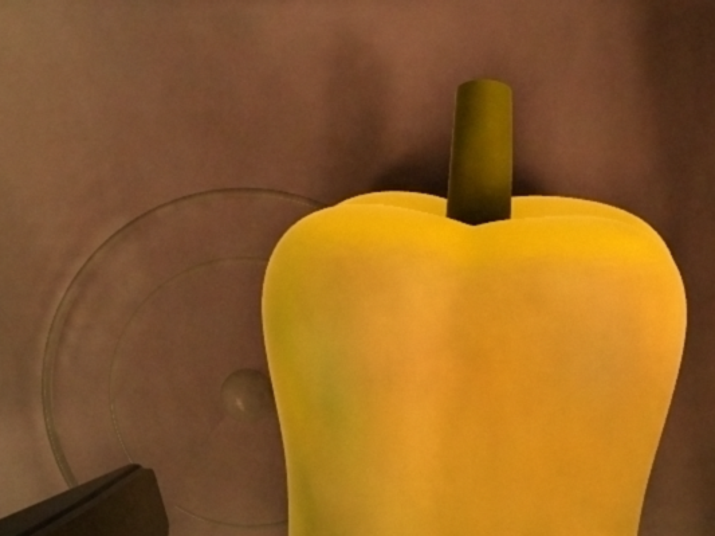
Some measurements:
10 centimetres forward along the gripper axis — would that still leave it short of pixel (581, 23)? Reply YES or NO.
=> NO
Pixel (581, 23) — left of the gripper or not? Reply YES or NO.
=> NO
